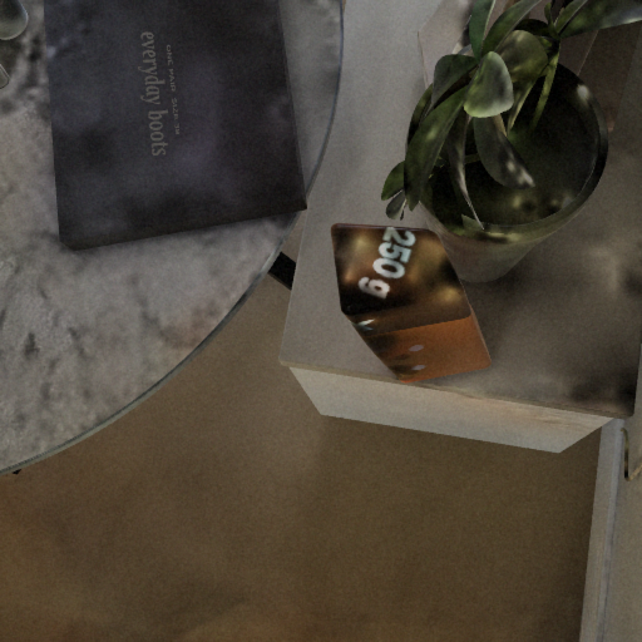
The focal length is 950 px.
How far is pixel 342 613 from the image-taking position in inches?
63.75

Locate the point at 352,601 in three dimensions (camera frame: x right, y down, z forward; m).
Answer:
(0.055, 0.478, 1.623)

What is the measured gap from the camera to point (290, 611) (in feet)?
5.341

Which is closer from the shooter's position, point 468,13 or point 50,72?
point 50,72

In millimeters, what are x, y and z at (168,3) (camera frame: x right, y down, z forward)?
(-171, -356, 1067)

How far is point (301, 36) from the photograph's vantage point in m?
1.079

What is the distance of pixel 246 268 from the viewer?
101.7 centimetres

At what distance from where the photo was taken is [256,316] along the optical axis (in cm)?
176.4

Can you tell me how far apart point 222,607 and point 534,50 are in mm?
1173

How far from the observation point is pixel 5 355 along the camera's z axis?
1020 mm

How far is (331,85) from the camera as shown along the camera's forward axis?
3.479ft

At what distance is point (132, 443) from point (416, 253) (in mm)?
1017

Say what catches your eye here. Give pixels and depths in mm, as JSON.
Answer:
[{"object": "potted plant", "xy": [504, 108], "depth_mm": 622}, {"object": "brown-orange package", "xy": [411, 334], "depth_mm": 926}]

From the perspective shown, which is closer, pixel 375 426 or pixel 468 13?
pixel 468 13

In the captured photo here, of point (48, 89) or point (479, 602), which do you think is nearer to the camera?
point (48, 89)

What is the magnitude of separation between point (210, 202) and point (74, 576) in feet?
3.076

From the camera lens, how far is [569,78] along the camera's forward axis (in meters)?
0.881

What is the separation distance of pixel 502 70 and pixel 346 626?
1.201m
